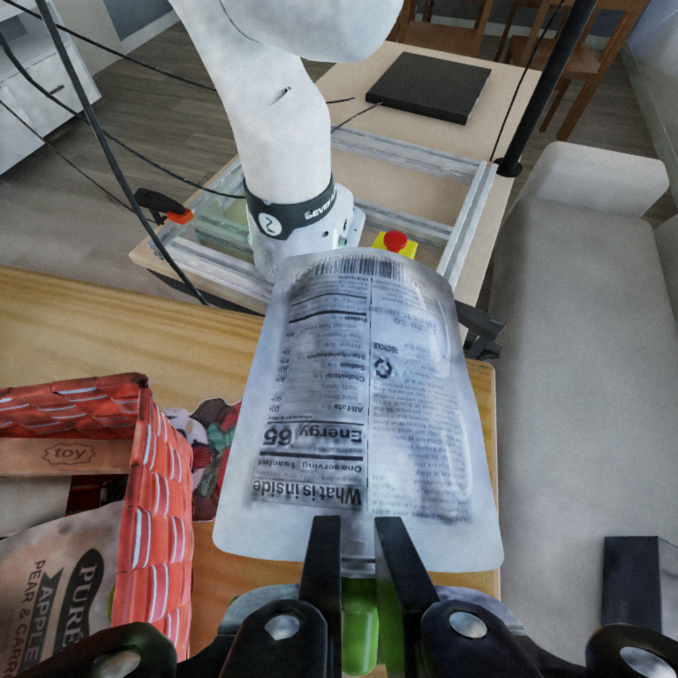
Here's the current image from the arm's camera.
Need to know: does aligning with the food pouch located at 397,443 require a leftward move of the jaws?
no
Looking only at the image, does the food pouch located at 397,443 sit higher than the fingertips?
yes
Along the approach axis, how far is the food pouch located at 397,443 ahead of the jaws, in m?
0.008
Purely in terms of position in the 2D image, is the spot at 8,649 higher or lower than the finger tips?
lower
